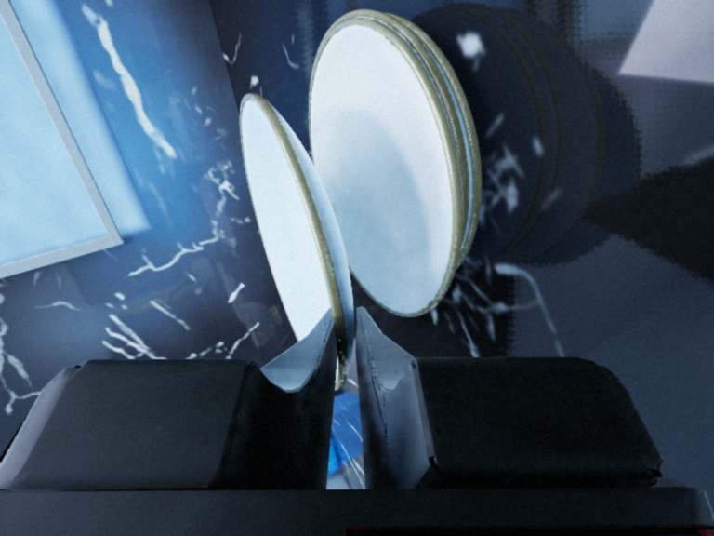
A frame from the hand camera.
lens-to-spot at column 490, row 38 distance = 0.144 m.
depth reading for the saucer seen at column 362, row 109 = 0.192 m.
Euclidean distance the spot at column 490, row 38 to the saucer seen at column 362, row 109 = 0.070 m.
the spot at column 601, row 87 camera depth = 0.117 m.
